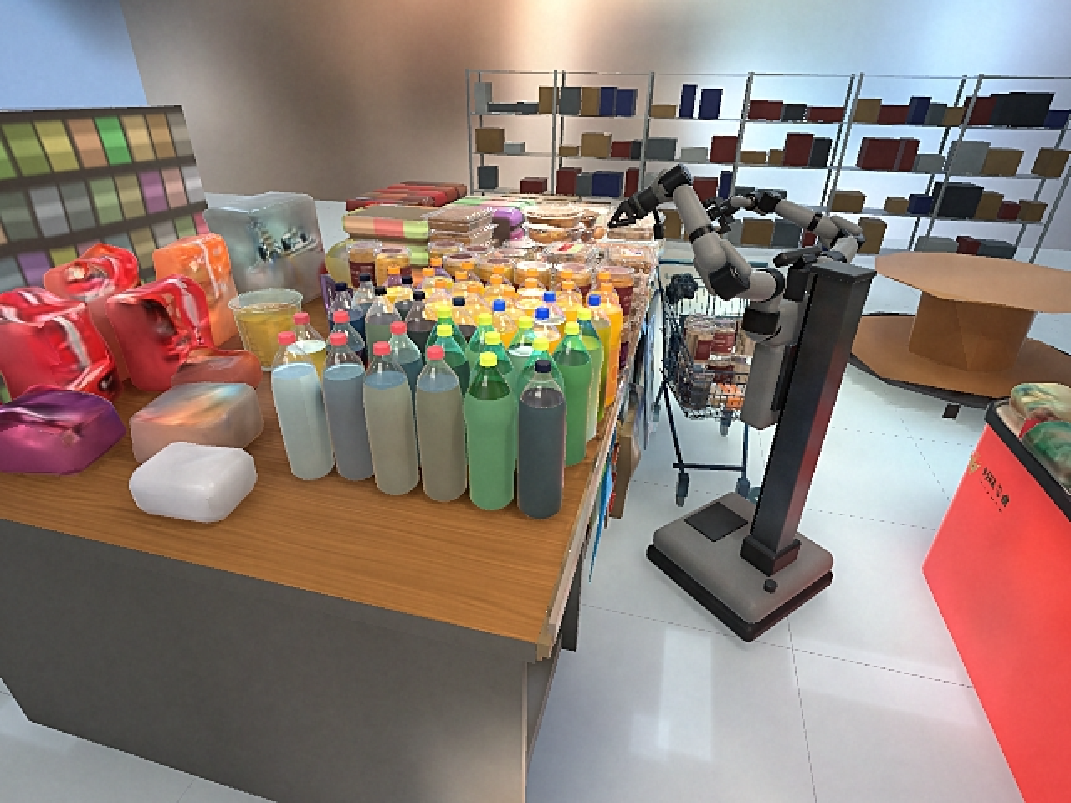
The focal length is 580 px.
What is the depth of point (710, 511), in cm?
223.7
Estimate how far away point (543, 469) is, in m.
1.099
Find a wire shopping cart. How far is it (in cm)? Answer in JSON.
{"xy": [676, 290], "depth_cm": 268.0}
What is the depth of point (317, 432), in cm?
122.4
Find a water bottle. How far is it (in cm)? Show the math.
Pixel: (387, 417)
Opposite edges: (366, 421), (413, 415)
Span in the image = sqrt((413 - 366)^2 + (421 - 415)^2) = 47 px
True span: about 9.1 cm
Distance from the camera = focal length * true span / span in the image = 580 * 9.1 / 47 = 112.3 cm
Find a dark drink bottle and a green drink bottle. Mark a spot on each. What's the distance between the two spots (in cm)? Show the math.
Dark drink bottle: at (538, 462), depth: about 109.2 cm
Green drink bottle: at (481, 419), depth: about 107.4 cm
Offset in the image plane: about 13.5 cm
Depth offset = 109.2 - 107.4 = 1.8 cm
Straight-line distance = sqrt(offset in the image plane^2 + depth offset^2) = sqrt(13.5^2 + 1.8^2) = 13.6 cm
